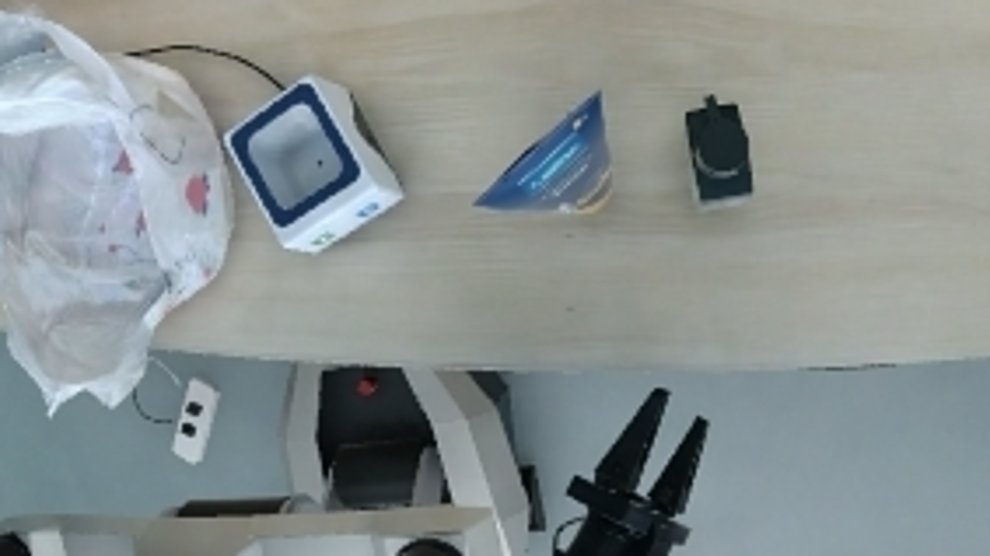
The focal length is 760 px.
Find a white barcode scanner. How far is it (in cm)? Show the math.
Location: (348, 180)
Opposite edges: (276, 98), (352, 230)
Size in the image = sqrt((352 - 276)^2 + (230 - 98)^2) = 152 px
Real size ≈ 12.3 cm
Depth = focal length * real size / size in the image = 760 * 12.3 / 152 = 61.5 cm
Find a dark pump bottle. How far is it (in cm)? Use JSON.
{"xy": [722, 148], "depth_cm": 41.7}
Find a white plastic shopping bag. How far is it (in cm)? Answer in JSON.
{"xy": [85, 194], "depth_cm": 73.0}
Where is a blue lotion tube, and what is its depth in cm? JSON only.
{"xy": [568, 180], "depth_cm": 44.6}
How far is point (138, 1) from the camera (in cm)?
73.3
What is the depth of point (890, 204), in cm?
50.0
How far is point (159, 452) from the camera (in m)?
1.848
